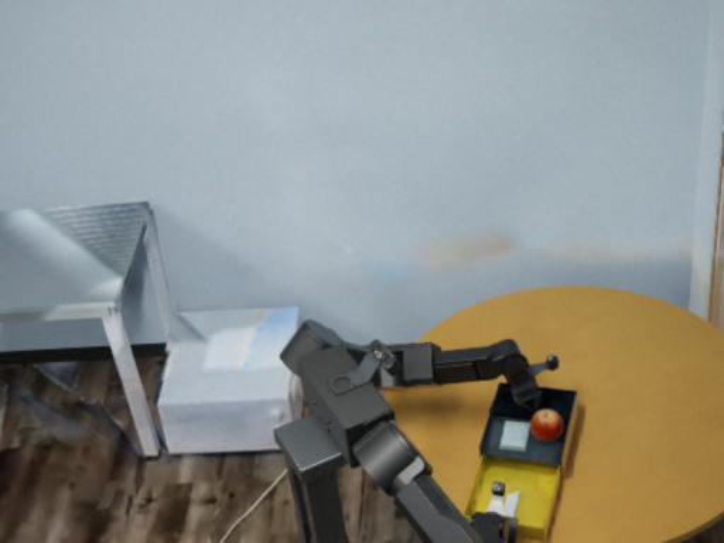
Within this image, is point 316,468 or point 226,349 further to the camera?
point 226,349

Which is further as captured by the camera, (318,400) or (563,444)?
(563,444)

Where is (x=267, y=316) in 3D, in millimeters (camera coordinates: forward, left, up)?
(4403, 347, -165)

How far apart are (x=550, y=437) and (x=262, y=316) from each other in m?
1.703

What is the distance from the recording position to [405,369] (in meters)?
2.998

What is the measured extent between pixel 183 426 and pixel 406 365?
4.635ft

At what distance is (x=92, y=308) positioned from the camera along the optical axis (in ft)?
12.509

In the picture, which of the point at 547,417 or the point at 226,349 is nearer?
the point at 547,417

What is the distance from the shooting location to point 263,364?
418.4 cm

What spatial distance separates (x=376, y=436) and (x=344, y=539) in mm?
402

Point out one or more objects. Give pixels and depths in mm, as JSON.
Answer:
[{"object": "small plastic package", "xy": [521, 431], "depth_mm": 2997}]

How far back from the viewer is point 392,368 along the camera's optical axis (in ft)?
8.336

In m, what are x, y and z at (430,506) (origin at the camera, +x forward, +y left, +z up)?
(2.353, -0.135, -0.465)

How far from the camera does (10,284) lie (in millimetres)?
3920

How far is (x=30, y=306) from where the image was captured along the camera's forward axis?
12.506 feet

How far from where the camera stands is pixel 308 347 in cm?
269.2

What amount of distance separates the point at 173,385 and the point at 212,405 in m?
0.165

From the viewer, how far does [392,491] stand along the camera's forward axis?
2408mm
